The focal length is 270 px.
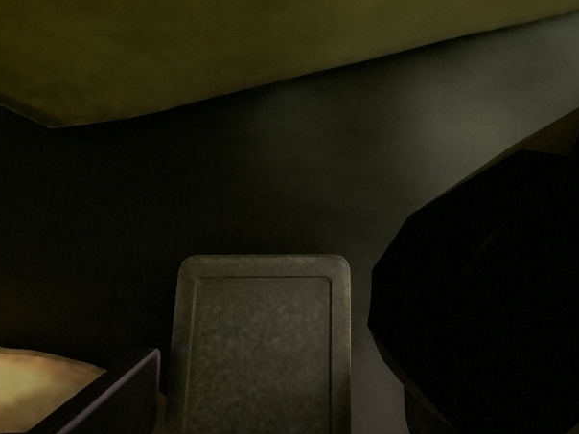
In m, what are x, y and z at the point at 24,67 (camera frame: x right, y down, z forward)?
(-0.069, -0.039, 0.072)

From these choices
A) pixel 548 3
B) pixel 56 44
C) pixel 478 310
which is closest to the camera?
pixel 478 310

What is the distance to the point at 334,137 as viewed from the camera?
0.385 feet

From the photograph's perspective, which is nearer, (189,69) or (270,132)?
(189,69)

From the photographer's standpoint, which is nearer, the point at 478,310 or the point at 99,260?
the point at 478,310

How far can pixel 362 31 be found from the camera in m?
0.097

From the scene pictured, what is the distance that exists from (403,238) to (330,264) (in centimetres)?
6.2

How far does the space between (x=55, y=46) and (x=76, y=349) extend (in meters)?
0.100

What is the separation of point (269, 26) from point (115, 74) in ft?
0.158

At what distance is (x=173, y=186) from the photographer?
0.113 meters

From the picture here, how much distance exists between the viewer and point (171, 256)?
10.8 cm

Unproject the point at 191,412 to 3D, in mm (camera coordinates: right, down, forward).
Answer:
(-26, 51, 72)

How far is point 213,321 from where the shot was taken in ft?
0.248

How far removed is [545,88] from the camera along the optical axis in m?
0.123

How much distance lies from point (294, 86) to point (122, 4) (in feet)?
0.232

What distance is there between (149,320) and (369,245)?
0.090m

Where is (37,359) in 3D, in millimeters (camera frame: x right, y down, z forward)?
(-79, 45, 88)

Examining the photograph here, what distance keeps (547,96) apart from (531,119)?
0.048 ft

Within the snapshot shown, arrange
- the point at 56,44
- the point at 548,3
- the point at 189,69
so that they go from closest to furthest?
the point at 56,44 → the point at 189,69 → the point at 548,3

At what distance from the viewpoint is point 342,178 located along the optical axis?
0.376ft

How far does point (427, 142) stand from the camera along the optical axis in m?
0.118

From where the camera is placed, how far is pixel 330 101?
12.0cm

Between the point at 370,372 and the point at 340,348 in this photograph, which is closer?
the point at 340,348
